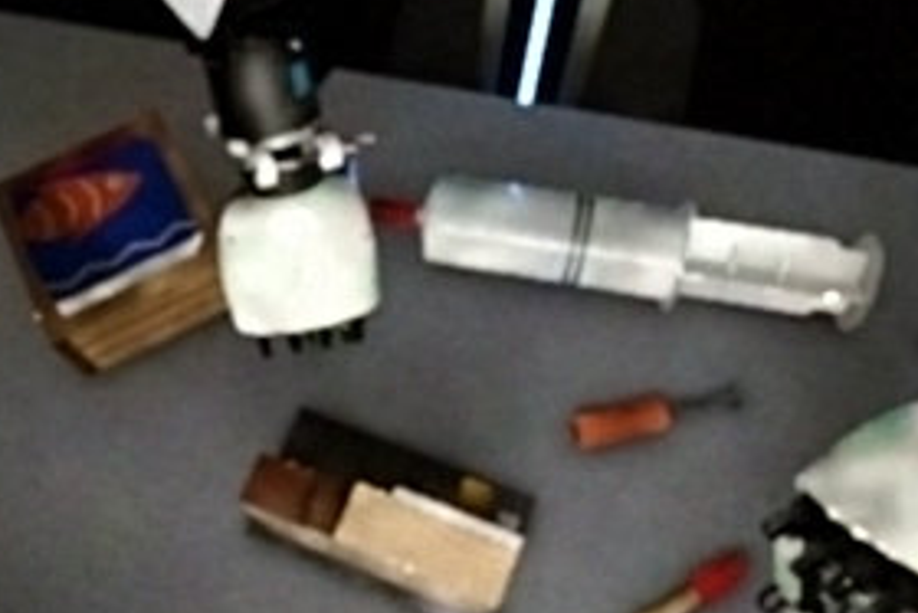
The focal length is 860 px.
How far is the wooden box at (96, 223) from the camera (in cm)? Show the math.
Real size ~ 12.4 cm
Edge pixels: (29, 256), (176, 186)
Size in the image = sqrt((176 - 29)**2 + (256 - 186)**2) = 163 px
Distance = focal length * real size / size in the image = 860 * 12.4 / 163 = 65.4 cm
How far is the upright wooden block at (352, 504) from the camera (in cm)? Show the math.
Real size ~ 16.5 cm
Edge pixels: (255, 465), (511, 568)
Size in the image = sqrt((511 - 255)**2 + (568 - 465)**2) = 276 px
Distance = focal length * real size / size in the image = 860 * 16.5 / 276 = 51.4 cm
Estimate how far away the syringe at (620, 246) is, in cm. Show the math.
Real size ~ 34.1 cm
Edge pixels: (416, 220), (881, 280)
Size in the image = sqrt((881 - 416)**2 + (280 - 220)**2) = 469 px
Distance = focal length * real size / size in the image = 860 * 34.1 / 469 = 62.5 cm
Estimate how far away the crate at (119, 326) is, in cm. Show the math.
Real size ~ 16.8 cm
Edge pixels: (67, 151), (159, 340)
Size in the image = sqrt((159 - 67)**2 + (340 - 151)**2) = 210 px
Distance = focal length * real size / size in the image = 860 * 16.8 / 210 = 68.8 cm
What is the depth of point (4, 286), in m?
0.74
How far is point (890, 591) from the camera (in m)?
0.41
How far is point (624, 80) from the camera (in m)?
1.37
